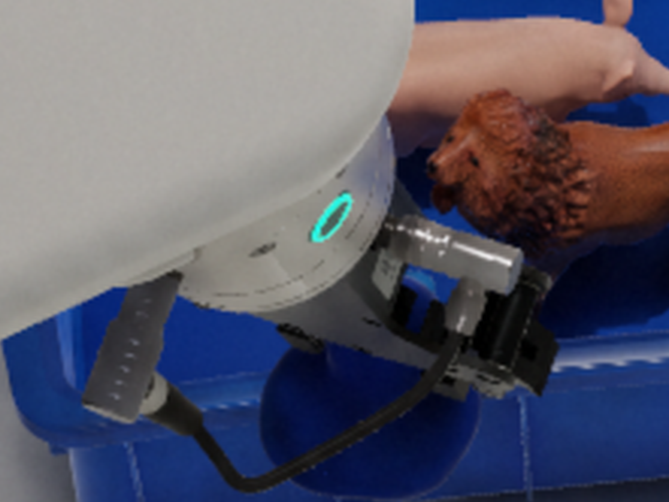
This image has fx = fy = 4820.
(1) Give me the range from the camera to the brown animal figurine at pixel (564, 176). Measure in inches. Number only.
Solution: 46.6
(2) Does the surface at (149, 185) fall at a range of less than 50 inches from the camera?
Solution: yes
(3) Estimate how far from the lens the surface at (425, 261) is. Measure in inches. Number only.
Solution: 37.6
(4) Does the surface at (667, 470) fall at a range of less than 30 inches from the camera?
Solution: no
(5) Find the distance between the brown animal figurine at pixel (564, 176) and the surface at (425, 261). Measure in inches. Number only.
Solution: 9.1
